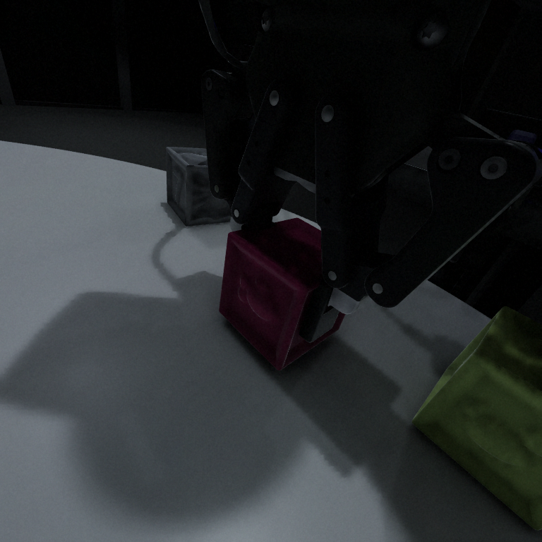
the surface at x=298, y=444 depth (from camera) ... 12.3 cm
more distant: the surface at x=274, y=257 or the surface at x=223, y=219 ... The surface at x=223, y=219
true distance the surface at x=274, y=257 to the surface at x=8, y=147 ... 39.3 cm
farther target (the surface at x=353, y=436, the surface at x=8, y=147) ... The surface at x=8, y=147
camera depth of the surface at x=102, y=420 ... 11.6 cm
the surface at x=91, y=240 observed depth ... 21.5 cm
